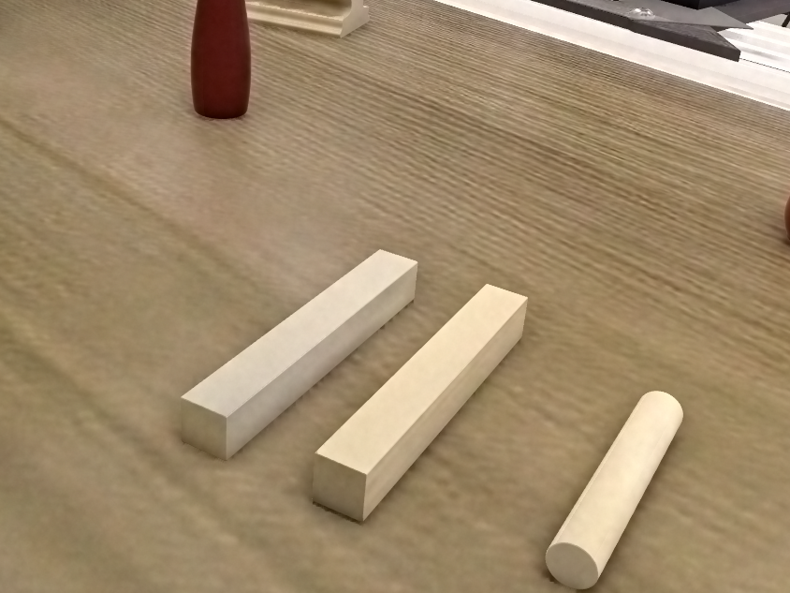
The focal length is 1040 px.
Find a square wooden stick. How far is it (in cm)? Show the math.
Location: (243, 386)
Edge pixels: (277, 325), (322, 377)
Size in the image = √((322 - 277)² + (377 - 325)²) = 69 px
Actual size ≈ 1.3 cm
Depth = focal length · actual size / size in the image = 1040 · 1.3 / 69 = 19.6 cm
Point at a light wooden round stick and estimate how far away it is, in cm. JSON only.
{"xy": [577, 550], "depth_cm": 15.6}
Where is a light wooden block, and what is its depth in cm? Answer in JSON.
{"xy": [292, 0], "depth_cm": 42.5}
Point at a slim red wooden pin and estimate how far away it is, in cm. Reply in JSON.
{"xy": [216, 54], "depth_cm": 31.4}
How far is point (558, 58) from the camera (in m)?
0.415
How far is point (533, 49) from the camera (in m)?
0.425
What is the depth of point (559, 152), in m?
0.323
